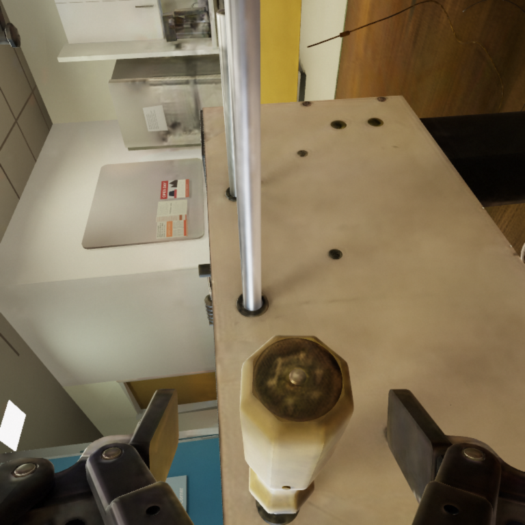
Question: Is the spot at pixel [427, 174] beyond where the jaws end up after a 600 mm advance along their pointing direction? True or false?
Answer: false

Question: what's the side-to-side gap from the fingers to the spot at pixel [517, 465]
Answer: right: 160 mm

Question: Shift the hand to face the spot at pixel [223, 152]: how much over and up or down?
Answer: left: 55 mm / up: 141 mm

Question: Would you say the spot at pixel [427, 174] is left or right of the gripper?
Answer: right

Question: What's the vertical misalignment between the gripper heading and the spot at pixel [427, 174], seen in the wrist cam?
Answer: up: 111 mm

Question: what's the forward distance to the spot at pixel [517, 465] from the fingertips along the approach axis
Answer: 98 mm

